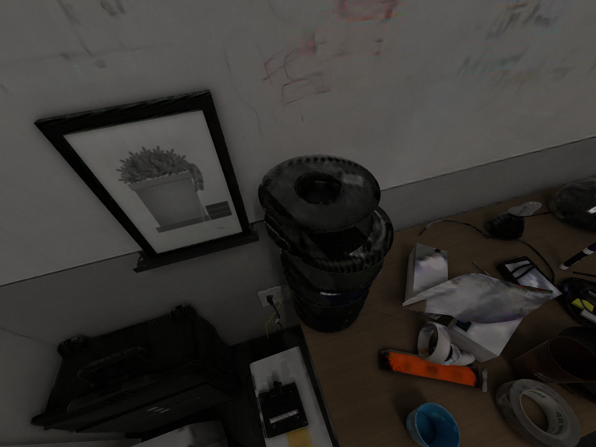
For a two-finger grasp, how wide is the filament spool at (311,212)? [metres]
0.174 metres
How far is the brown cup at (574,355) from me, looking through this camera? [metres]
0.481 metres
Give me the direct distance from the filament spool at (311,212) to the hard case at (189,381). [metres]
0.754 metres
